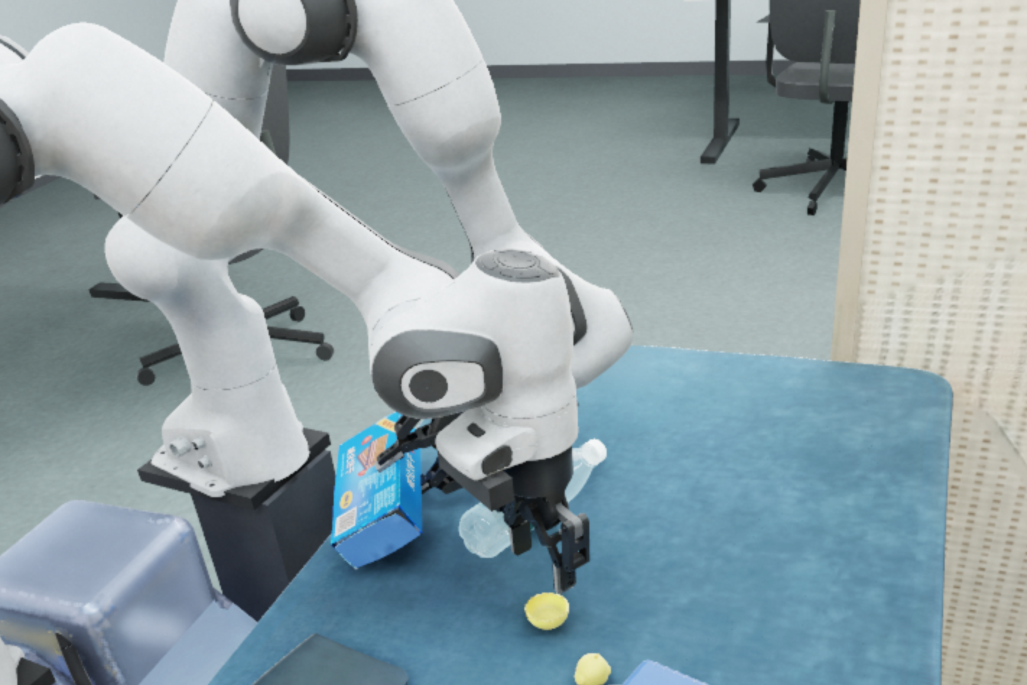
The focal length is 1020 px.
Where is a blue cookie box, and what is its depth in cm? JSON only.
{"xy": [371, 535], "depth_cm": 115.7}
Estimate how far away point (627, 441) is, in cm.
137.3
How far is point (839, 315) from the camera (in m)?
1.49
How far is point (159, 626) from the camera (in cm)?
123.5
